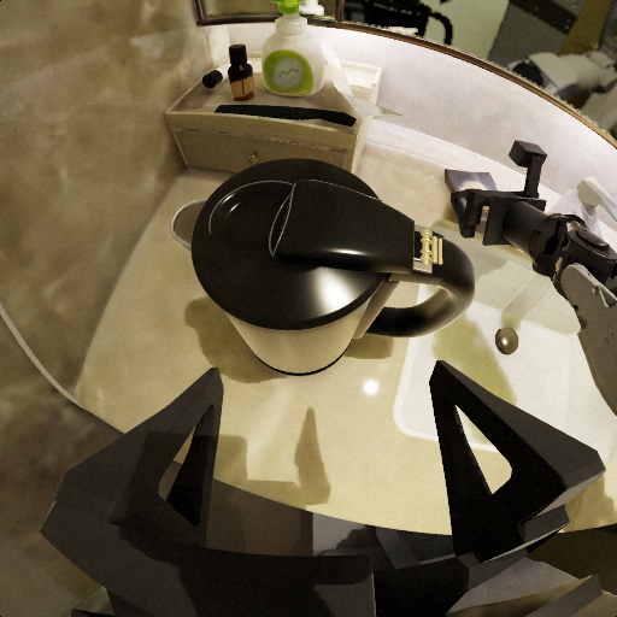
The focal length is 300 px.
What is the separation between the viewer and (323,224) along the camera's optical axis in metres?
0.14

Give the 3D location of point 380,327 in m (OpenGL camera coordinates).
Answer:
(0.065, -0.017, -0.268)

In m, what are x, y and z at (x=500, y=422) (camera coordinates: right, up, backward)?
(0.054, -0.032, -0.068)

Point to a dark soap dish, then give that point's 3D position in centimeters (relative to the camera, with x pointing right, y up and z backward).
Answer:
(453, 182), at (21.4, 18.6, -37.9)

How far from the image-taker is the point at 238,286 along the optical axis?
0.15m

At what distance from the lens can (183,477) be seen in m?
0.09

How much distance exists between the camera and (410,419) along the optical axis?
43.1 centimetres

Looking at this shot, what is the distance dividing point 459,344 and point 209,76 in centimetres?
58.0

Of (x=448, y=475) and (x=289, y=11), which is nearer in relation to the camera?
(x=448, y=475)

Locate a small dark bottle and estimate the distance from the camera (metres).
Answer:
(242, 92), 0.307 metres

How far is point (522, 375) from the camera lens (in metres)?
0.45

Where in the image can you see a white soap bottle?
(291, 70)

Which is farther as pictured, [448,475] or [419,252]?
[419,252]

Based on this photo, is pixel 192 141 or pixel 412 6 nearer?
pixel 412 6

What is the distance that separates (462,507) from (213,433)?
0.10 metres

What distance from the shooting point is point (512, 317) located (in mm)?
483

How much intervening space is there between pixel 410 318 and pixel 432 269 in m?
0.12

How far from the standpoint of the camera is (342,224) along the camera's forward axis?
14.2 centimetres

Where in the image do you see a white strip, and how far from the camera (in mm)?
(362,106), 253 mm

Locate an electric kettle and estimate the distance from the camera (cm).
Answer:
(328, 248), 13.8 cm

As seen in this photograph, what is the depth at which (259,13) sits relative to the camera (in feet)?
0.84

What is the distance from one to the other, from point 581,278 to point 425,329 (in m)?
0.16
